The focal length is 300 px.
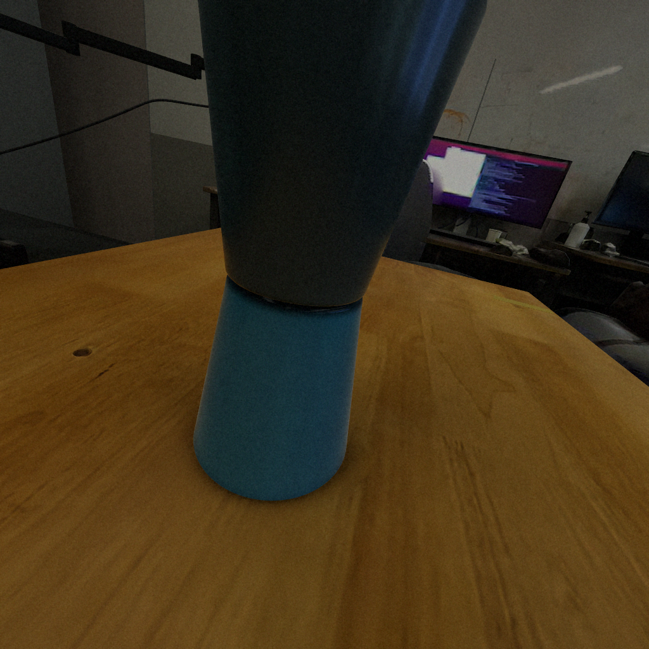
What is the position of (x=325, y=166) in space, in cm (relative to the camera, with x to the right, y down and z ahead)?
(0.0, -3.9, 7.4)

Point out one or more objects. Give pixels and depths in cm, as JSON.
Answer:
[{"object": "blue cup", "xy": [303, 417], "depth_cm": 11.5}]

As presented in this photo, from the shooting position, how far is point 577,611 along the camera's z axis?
0.365ft

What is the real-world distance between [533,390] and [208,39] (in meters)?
0.296

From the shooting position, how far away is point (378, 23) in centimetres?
6.1

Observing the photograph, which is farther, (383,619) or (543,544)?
(543,544)

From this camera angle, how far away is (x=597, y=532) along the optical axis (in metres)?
0.143

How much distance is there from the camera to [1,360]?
168mm

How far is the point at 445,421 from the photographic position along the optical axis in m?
0.193

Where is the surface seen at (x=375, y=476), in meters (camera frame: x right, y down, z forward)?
(0.025, 0.074, 0.146)

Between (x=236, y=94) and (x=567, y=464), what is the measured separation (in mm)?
241

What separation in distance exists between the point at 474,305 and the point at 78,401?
0.447 m

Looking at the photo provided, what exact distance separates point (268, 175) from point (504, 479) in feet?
0.598

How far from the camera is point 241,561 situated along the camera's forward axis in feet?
0.345

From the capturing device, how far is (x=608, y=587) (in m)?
0.121

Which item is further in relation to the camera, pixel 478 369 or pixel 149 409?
pixel 478 369

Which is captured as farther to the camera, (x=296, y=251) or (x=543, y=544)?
(x=543, y=544)

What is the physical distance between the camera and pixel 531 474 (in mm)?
167
